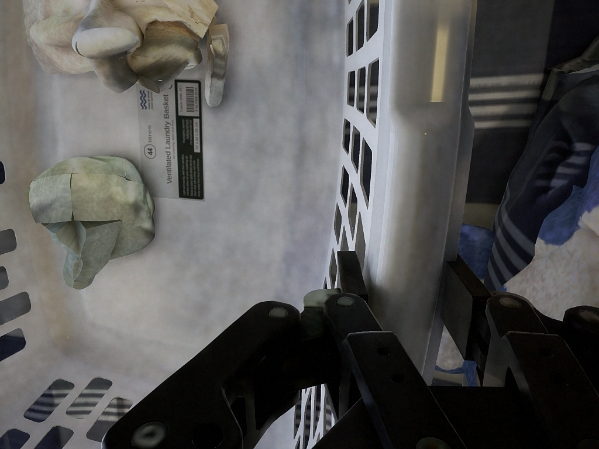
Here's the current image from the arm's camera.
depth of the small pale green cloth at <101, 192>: 0.387 m
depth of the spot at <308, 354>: 0.122 m
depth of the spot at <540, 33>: 0.354 m
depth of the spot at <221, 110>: 0.399 m
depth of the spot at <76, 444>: 0.415 m
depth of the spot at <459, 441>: 0.076 m
